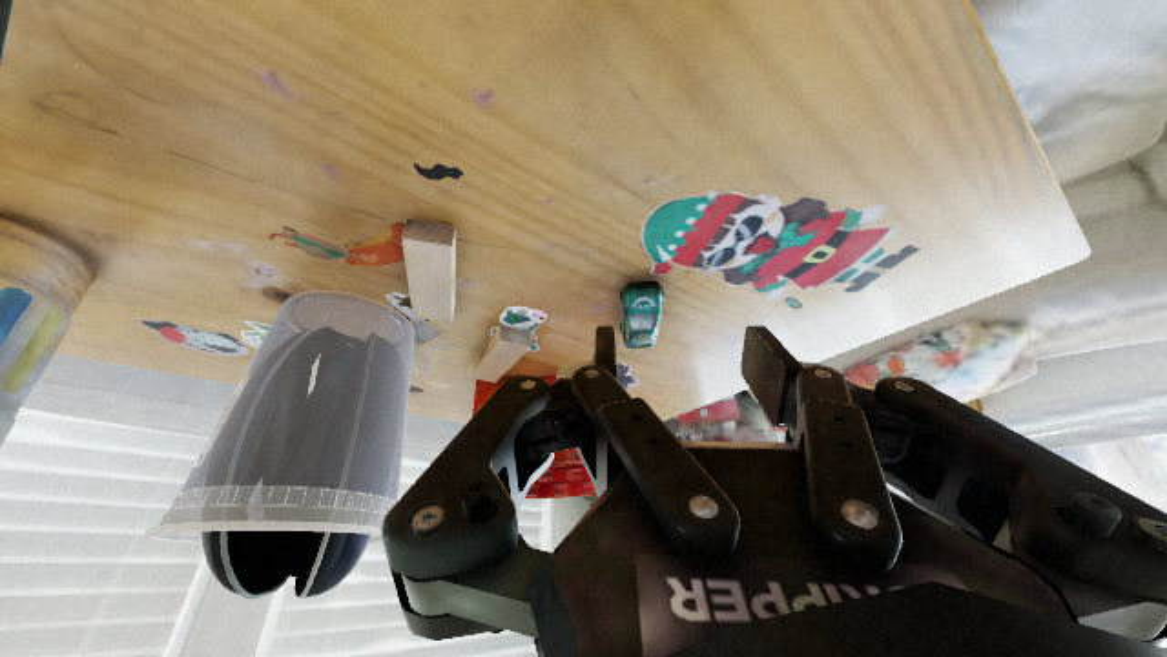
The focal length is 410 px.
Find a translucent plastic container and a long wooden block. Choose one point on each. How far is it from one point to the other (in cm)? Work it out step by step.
Translucent plastic container: at (325, 378), depth ~ 23.0 cm
Long wooden block: at (431, 254), depth ~ 21.5 cm
Difference in the image plane ~ 9.3 cm
Depth difference = 23.0 - 21.5 = 1.5 cm
Distance = sqrt(difference in the image plane**2 + depth difference**2) = sqrt(9.3**2 + 1.5**2) = 9.4 cm
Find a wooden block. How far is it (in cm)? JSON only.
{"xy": [500, 360], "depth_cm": 32.3}
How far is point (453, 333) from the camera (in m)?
0.313
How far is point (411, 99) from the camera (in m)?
0.160
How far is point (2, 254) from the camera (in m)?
0.197
